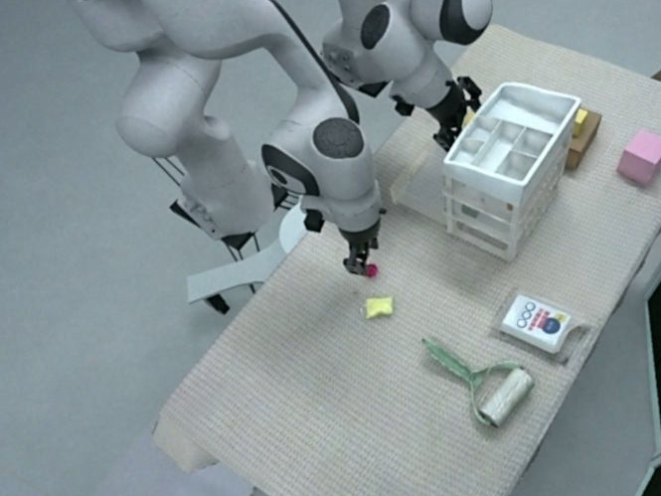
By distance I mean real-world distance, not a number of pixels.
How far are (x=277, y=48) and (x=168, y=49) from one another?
0.210 m

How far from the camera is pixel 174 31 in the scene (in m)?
0.710

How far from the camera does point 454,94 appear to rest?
103.3cm

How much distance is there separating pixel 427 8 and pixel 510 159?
0.900ft

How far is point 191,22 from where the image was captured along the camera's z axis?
0.693 metres

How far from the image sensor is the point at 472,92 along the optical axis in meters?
1.126

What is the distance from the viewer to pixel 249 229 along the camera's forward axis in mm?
1216

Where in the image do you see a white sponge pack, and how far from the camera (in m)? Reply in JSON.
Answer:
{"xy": [536, 319], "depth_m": 0.958}

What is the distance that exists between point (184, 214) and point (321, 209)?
47.7 cm

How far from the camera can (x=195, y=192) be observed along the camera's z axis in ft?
3.900

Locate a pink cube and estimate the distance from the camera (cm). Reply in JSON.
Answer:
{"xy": [645, 145], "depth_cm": 106.5}

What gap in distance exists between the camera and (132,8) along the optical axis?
2.722ft

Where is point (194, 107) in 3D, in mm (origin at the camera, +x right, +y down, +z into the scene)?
(-209, -219, 955)

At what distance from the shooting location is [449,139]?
1.085 meters

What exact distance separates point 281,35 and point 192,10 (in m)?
0.137

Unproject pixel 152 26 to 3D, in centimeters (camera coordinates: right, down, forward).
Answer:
(-24.1, -30.6, 86.0)

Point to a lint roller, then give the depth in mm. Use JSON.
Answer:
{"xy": [492, 414], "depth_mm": 875}
